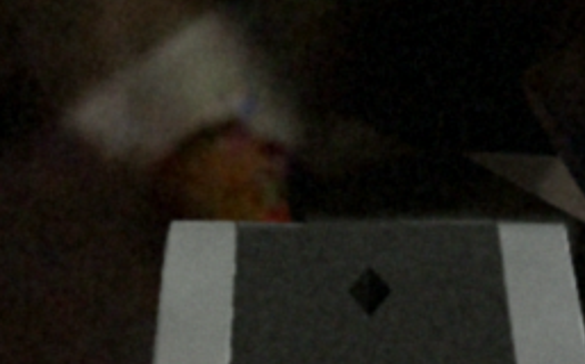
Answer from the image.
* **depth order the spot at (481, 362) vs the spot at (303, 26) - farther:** The spot at (303, 26)
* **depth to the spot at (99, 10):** 98.1 cm
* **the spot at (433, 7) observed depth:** 102.2 cm
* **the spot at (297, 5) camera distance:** 100.4 cm
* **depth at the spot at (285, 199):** 102.9 cm
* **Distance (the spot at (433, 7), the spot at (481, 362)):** 95.0 cm
